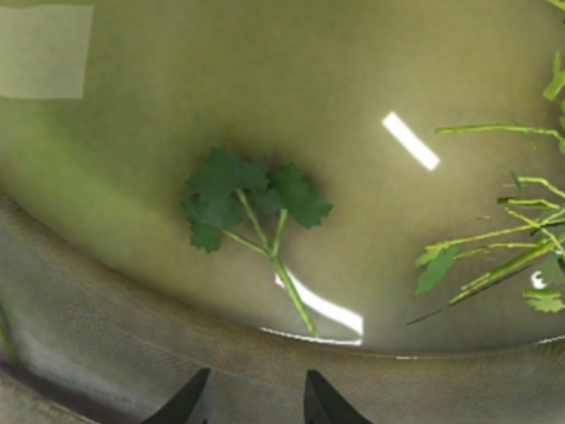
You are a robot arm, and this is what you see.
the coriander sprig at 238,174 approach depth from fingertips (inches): 1.1
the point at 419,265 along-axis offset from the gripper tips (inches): 1.3
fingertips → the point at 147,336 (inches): 2.6
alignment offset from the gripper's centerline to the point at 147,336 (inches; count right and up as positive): (-1.9, -0.6)
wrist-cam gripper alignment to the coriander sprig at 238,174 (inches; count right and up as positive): (-0.2, +2.2)
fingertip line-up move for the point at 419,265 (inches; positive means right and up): (+2.3, +0.9)
